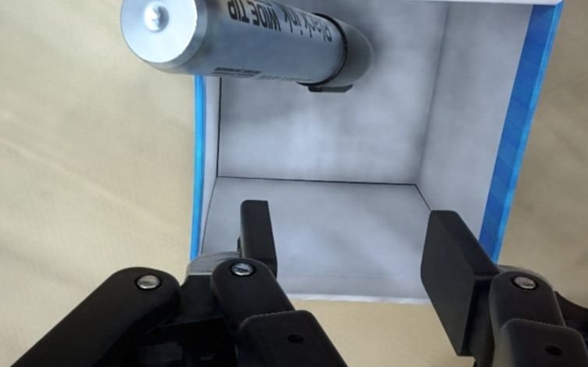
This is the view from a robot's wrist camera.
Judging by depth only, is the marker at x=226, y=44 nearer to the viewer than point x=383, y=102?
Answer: yes
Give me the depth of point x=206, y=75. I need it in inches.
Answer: About 5.4 in from the camera.
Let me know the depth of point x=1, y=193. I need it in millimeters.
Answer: I'd estimate 269 mm.
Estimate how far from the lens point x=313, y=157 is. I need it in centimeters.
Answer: 26.7 cm or so.
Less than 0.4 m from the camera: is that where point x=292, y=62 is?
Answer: yes
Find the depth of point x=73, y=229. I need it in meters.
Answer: The camera is 0.277 m from point x=73, y=229.
